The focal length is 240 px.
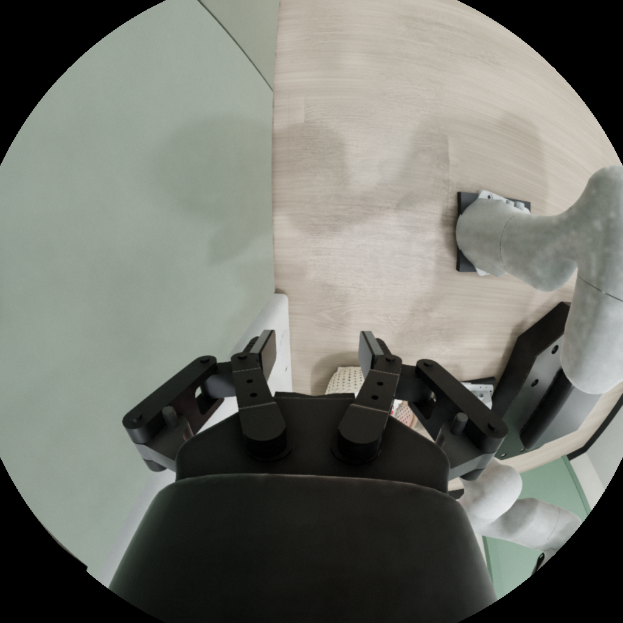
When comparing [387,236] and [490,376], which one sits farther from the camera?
[490,376]

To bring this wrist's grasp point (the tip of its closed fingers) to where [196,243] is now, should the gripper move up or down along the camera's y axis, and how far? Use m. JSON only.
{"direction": "up", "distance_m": 0.081}

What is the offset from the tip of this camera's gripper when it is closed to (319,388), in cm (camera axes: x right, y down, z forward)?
(1.9, 19.3, 48.5)

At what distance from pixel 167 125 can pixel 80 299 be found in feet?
0.431

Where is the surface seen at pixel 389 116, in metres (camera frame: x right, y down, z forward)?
(0.153, -0.384, 0.338)

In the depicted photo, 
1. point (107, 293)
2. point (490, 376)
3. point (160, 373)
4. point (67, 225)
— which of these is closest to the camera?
point (67, 225)

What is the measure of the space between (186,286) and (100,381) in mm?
105

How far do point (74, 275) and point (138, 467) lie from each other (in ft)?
0.423

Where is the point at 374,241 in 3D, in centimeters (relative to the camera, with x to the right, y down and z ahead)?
(12.8, -14.3, 45.5)

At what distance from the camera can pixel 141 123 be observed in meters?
0.088

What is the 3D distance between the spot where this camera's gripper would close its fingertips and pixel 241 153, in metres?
0.249

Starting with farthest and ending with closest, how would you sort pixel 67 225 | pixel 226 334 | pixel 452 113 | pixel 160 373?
pixel 452 113, pixel 226 334, pixel 160 373, pixel 67 225

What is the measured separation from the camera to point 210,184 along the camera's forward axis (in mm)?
188

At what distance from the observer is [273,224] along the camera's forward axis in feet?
1.530

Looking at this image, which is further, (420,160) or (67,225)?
(420,160)

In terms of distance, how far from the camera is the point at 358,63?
28.7 centimetres

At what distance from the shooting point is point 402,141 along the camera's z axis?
358 mm

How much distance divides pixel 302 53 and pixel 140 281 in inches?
21.98

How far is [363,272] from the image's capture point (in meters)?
0.486

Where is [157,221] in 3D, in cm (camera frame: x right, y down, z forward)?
(-10.6, -6.2, 13.0)

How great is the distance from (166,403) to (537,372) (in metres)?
0.719

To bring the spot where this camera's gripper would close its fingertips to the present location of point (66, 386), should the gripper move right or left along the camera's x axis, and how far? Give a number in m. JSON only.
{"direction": "left", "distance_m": 0.123}

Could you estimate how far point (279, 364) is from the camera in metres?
0.468

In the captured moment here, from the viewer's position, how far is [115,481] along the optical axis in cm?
8.3

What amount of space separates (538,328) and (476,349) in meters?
0.209

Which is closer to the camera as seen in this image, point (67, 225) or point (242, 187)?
point (67, 225)

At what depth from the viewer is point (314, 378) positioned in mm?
624
